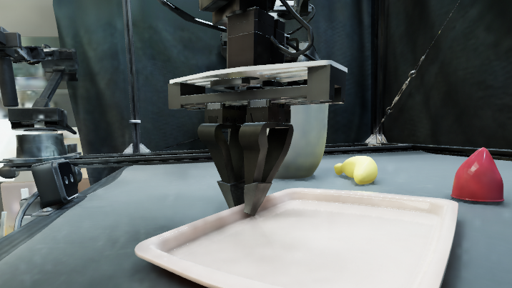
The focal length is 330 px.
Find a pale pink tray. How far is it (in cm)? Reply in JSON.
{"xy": [307, 256], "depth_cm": 18.8}
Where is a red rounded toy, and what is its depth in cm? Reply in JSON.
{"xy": [481, 184], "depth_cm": 30.4}
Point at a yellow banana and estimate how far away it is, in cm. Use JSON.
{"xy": [368, 171], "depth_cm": 41.7}
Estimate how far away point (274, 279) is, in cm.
16.2
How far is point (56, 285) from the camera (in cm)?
17.0
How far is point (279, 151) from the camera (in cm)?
26.9
